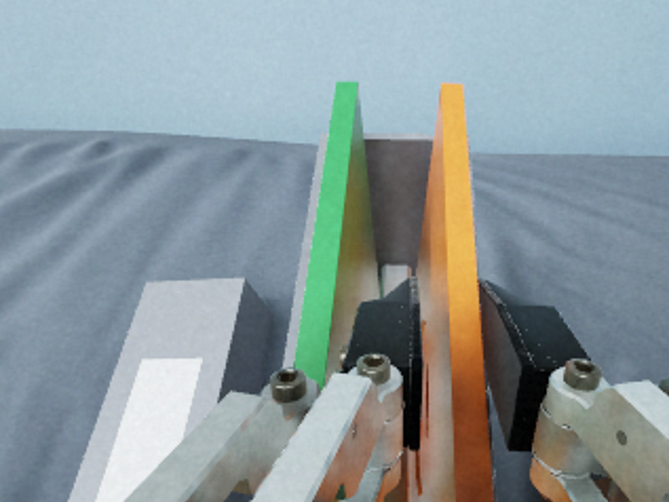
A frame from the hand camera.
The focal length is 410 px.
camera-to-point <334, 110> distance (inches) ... 6.0
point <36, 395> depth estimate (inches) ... 13.7
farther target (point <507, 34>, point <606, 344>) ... point <507, 34>
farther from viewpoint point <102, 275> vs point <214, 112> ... point <214, 112>
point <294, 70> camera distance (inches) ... 19.3
